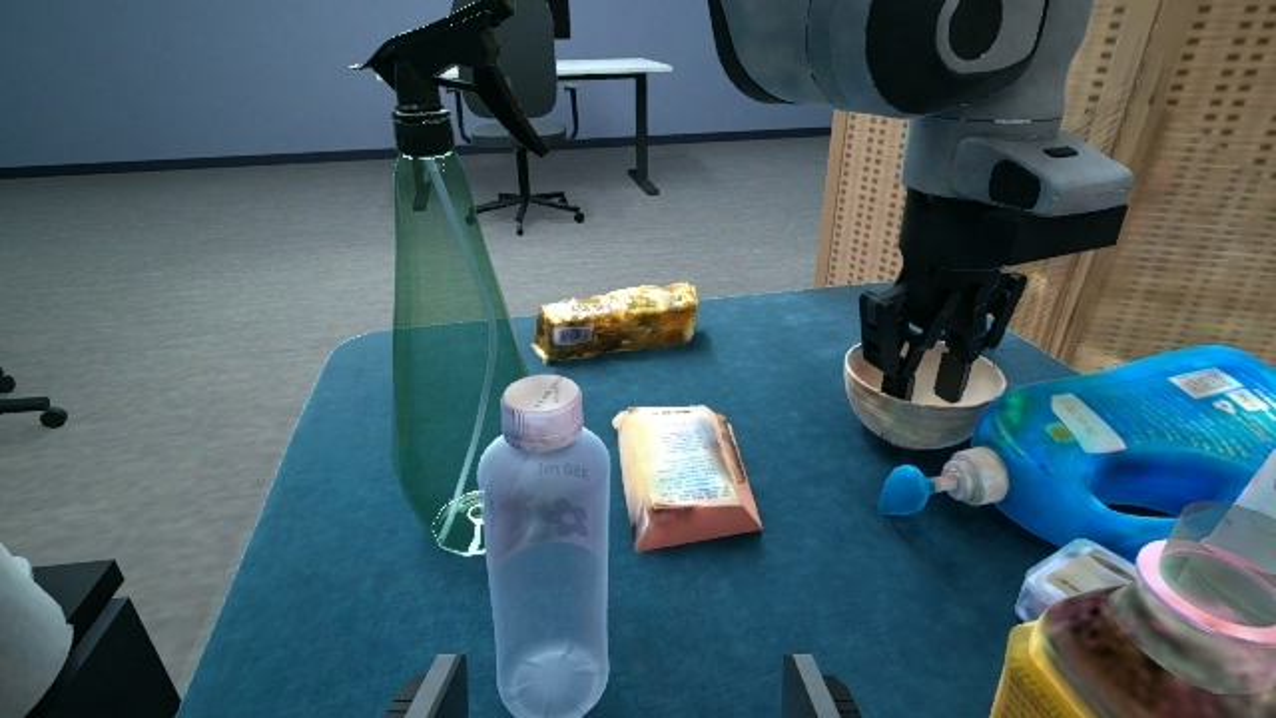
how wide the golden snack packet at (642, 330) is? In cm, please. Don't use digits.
Six centimetres.

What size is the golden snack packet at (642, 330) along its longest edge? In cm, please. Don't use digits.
Sixteen centimetres.

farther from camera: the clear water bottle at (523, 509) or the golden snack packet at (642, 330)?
The golden snack packet.

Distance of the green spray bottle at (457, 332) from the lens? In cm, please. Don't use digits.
Thirty-six centimetres.

